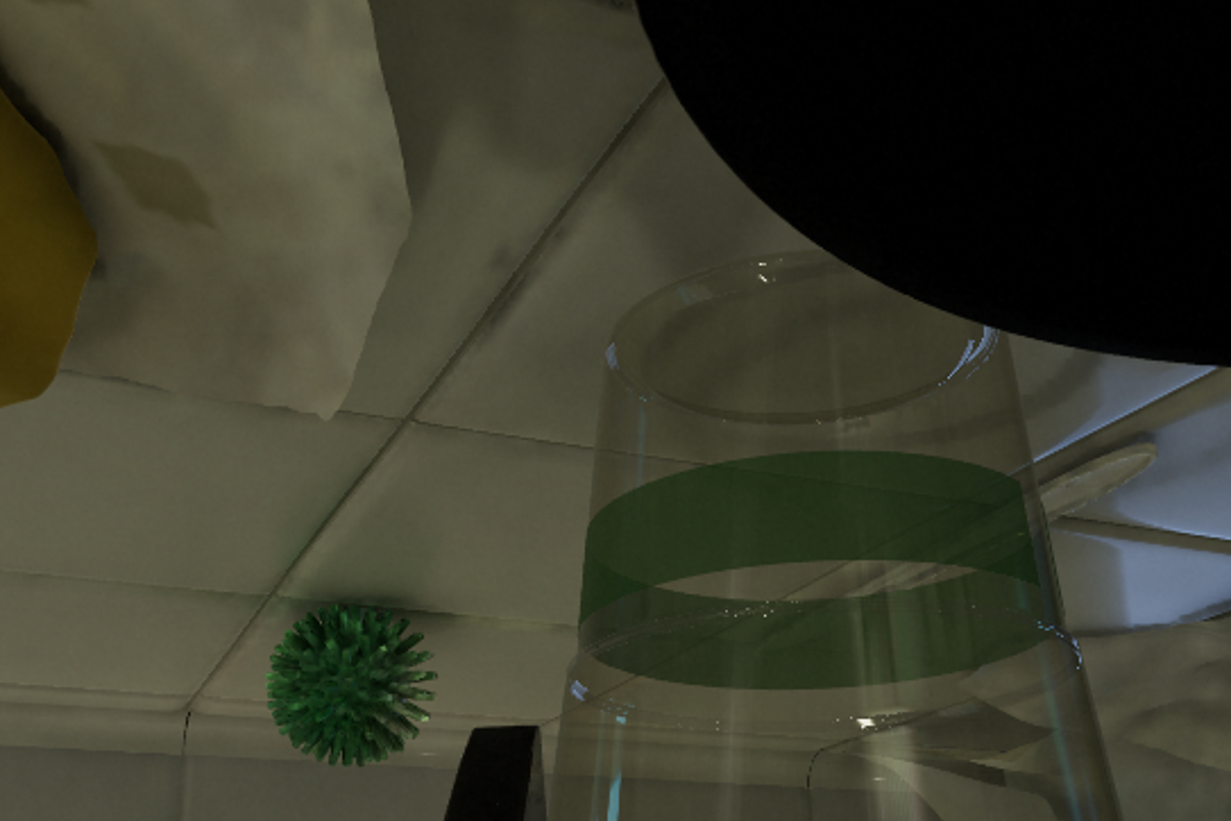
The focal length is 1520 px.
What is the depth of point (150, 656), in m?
0.39
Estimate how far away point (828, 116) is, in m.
0.07
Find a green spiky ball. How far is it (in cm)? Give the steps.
Pixel: (366, 683)
Endpoints: (351, 606), (351, 766)
Size in pixels = 766 - 606 = 160 px
Real size ≈ 3.7 cm
Distance = focal length × real size / size in pixels = 1520 × 3.7 / 160 = 35.1 cm
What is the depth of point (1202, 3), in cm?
8.5
